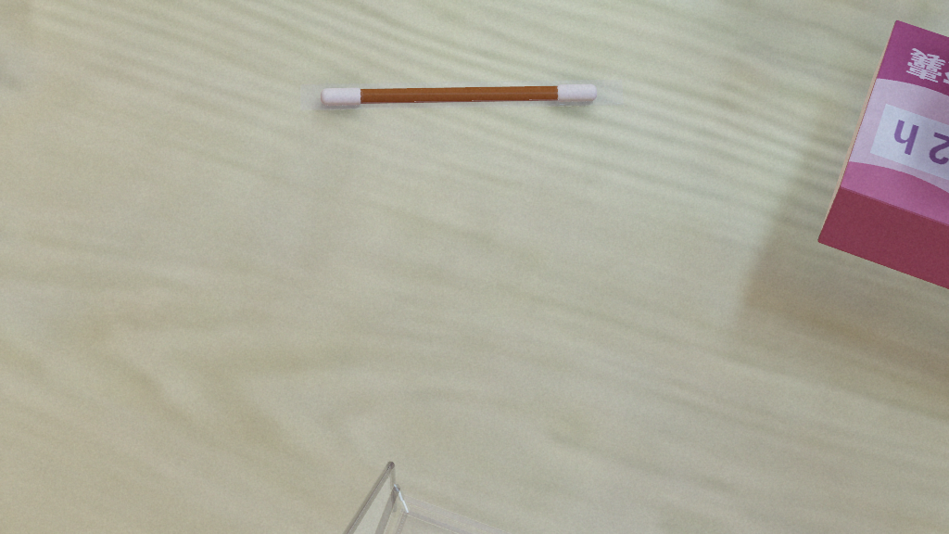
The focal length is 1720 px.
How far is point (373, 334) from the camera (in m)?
0.499
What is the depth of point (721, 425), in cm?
49.4
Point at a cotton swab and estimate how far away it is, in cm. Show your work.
Location: (480, 95)
Opposite edges: (300, 97), (622, 92)
Size in pixels = sqrt((622 - 300)^2 + (97 - 92)^2) = 322 px
Actual size: about 9.8 cm
Distance from the camera = focal length * actual size / size in pixels = 1720 * 9.8 / 322 = 52.3 cm
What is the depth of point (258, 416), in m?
0.491
